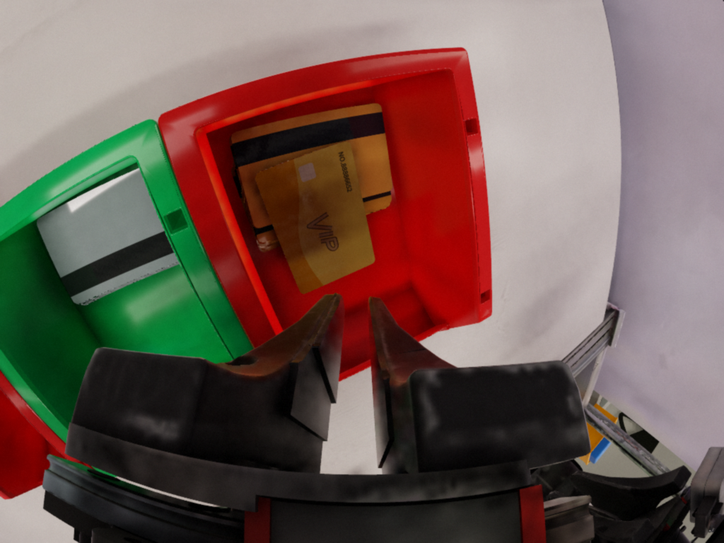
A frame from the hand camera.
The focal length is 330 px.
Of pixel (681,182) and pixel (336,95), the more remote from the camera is pixel (681,182).
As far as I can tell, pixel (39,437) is 6.1 inches from the camera.
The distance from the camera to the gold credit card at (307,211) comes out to 7.1 inches.
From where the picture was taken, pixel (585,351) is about 18.5 inches away.
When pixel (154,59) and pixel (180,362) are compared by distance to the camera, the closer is pixel (180,362).
